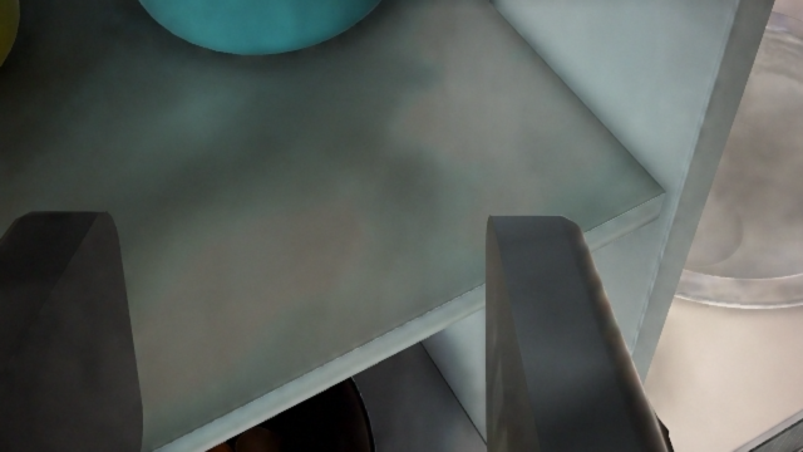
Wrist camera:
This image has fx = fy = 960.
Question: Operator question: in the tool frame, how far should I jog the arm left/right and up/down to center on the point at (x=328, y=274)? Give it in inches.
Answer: left by 0.3 inches, then down by 2.1 inches

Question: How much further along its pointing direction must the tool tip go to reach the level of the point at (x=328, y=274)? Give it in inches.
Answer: about 3.8 inches

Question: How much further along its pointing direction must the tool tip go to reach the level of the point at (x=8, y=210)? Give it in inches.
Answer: about 4.5 inches

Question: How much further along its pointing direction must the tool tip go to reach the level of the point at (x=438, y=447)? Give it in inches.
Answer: about 10.4 inches

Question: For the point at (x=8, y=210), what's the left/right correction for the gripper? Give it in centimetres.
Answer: left by 7.3 centimetres

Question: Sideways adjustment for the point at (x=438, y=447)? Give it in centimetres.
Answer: right by 2.3 centimetres

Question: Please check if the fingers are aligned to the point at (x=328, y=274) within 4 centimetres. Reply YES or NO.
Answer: NO

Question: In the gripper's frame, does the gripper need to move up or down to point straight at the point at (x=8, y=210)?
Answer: down

